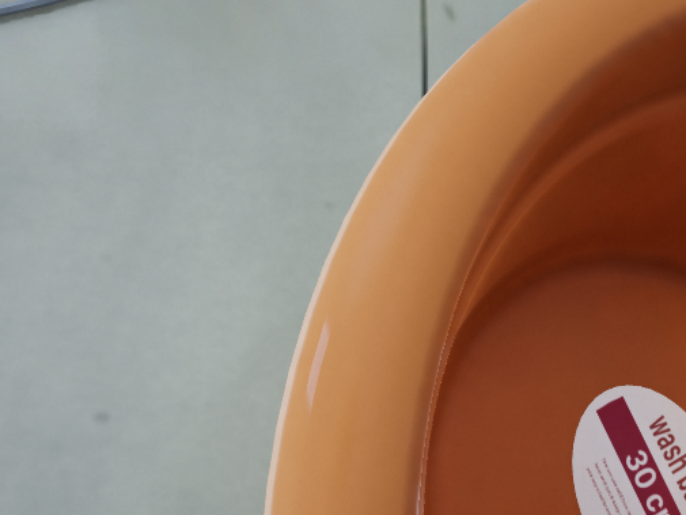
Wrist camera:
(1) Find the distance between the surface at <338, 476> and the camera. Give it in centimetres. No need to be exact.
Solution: Maybe 9 centimetres.
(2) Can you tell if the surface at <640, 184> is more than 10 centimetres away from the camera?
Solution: Yes.
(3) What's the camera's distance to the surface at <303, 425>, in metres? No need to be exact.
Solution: Estimated at 0.10 metres.
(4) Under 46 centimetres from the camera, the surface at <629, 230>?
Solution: Yes.
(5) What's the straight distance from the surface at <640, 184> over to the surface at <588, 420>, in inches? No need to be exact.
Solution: I get 3 inches.
